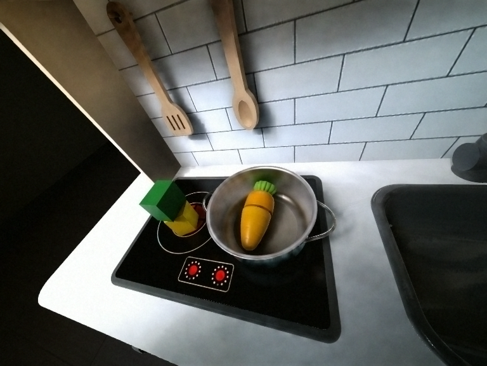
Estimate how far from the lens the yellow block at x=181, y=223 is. 22 cm
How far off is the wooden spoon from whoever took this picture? 21 cm
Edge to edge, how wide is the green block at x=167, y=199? 4 cm
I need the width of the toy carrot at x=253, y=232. 3 cm
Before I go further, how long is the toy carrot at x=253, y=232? 5 cm
